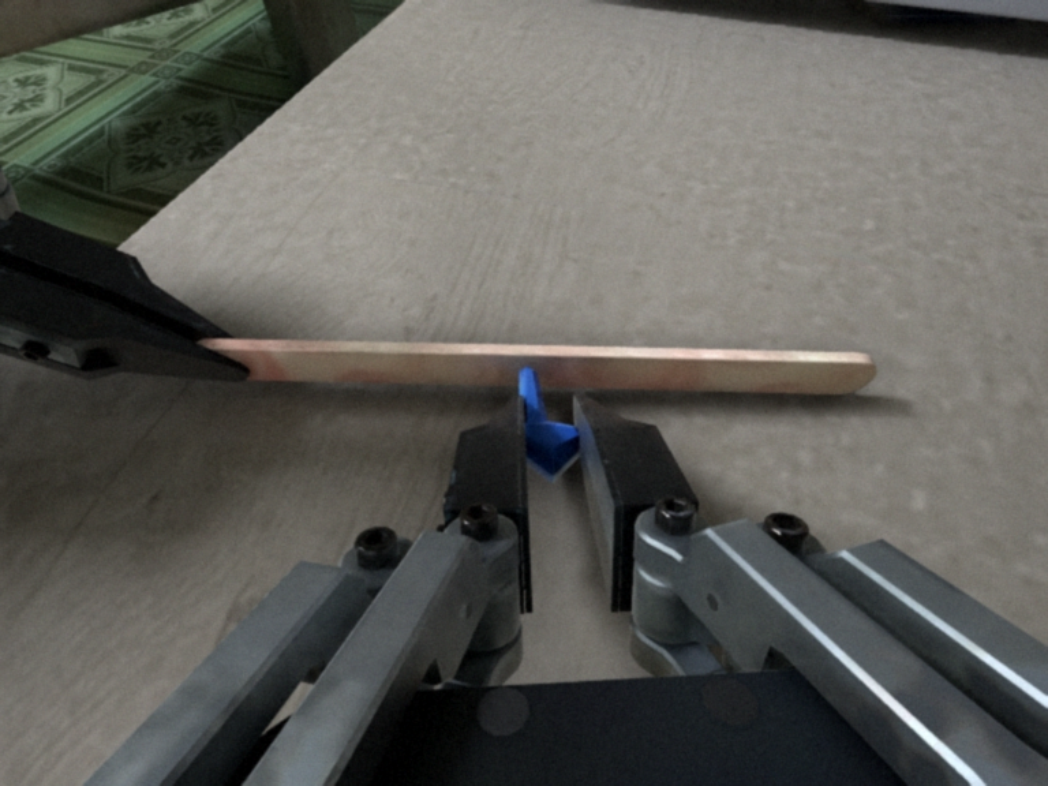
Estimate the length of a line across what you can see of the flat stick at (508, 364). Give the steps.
True size ≈ 17.0 cm
Edge pixels: (230, 358), (875, 374)
Apparent size = √((875 − 230)² + (374 − 358)²) = 645 px
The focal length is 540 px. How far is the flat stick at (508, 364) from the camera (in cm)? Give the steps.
Depth = focal length × true size ÷ apparent size = 540 × 17.0 ÷ 645 = 14.2 cm
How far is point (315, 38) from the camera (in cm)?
48.8
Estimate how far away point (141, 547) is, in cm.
13.1
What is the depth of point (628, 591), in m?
0.085
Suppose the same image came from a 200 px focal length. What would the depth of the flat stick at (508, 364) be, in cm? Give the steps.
Depth = focal length × true size ÷ apparent size = 200 × 17.0 ÷ 645 = 5.3 cm
